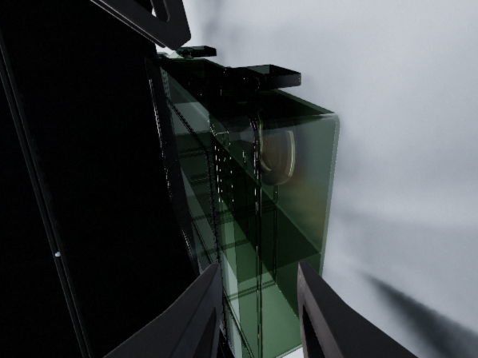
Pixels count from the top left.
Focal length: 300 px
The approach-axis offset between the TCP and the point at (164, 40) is 12.0 centimetres.
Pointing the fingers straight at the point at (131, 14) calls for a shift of 6.8 centimetres to the left and 8.7 centimetres up.
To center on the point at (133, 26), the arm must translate left.
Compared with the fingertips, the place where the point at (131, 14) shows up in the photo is higher.
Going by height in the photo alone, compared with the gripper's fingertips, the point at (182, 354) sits lower.
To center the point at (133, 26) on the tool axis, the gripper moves 8.7 centimetres to the left and 8.2 centimetres up.
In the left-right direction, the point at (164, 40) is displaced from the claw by 5.5 centimetres to the left.
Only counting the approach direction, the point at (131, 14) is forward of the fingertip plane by 11.1 centimetres.
